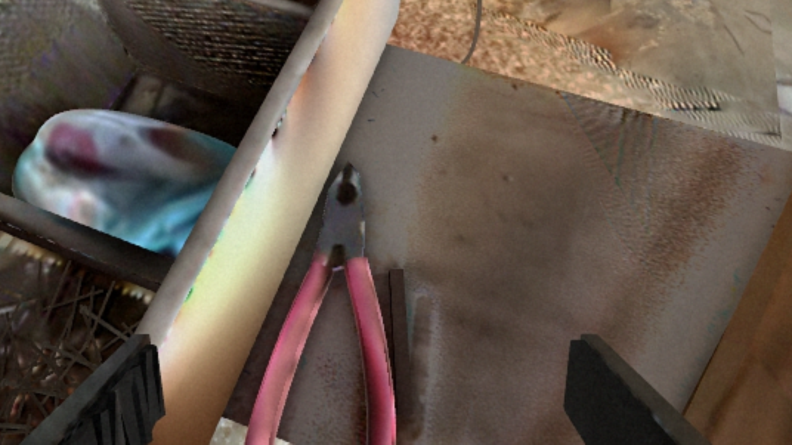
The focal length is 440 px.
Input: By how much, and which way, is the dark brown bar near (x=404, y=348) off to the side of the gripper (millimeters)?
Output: For the dark brown bar near (x=404, y=348): 24 millimeters right.
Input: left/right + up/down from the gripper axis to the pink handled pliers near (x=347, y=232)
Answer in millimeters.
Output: The alignment correction needed for the pink handled pliers near (x=347, y=232) in the gripper frame is 11 millimeters left and 25 millimeters down.
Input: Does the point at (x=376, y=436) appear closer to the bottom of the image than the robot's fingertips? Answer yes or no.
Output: Yes.
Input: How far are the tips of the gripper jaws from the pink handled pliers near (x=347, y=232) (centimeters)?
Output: Something like 18.2 centimeters.
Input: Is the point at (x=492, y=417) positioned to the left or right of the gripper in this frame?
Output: Looks like right.
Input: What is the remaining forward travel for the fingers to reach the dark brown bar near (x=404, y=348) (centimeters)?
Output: Close to 14.1 centimeters.
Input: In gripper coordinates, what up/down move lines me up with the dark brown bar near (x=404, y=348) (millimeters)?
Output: For the arm to point straight at the dark brown bar near (x=404, y=348), its up/down shift in the gripper's frame is 84 millimeters down.
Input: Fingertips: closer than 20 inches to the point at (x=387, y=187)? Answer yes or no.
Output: Yes.
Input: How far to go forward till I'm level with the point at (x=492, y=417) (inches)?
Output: Approximately 5.0 inches.
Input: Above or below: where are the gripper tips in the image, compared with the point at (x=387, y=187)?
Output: In the image, the gripper tips are below the point at (x=387, y=187).
